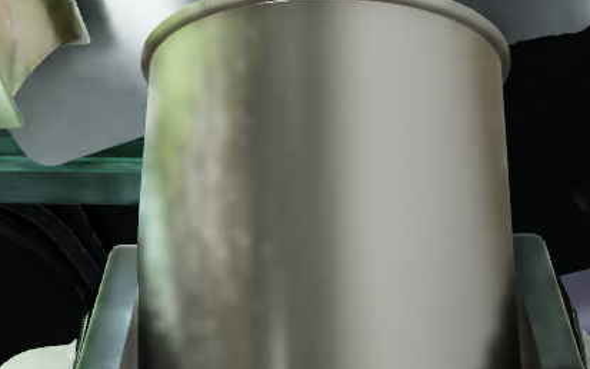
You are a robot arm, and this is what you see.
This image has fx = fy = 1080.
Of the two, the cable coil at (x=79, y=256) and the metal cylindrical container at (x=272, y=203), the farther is the cable coil.
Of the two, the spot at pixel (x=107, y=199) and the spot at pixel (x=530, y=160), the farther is the spot at pixel (x=530, y=160).
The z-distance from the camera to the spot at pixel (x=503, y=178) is 168 mm.
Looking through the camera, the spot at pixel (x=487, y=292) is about 155 mm away.
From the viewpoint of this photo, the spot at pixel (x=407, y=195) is 151 mm away.
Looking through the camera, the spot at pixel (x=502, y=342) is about 156 mm away.
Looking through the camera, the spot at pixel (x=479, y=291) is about 154 mm away.
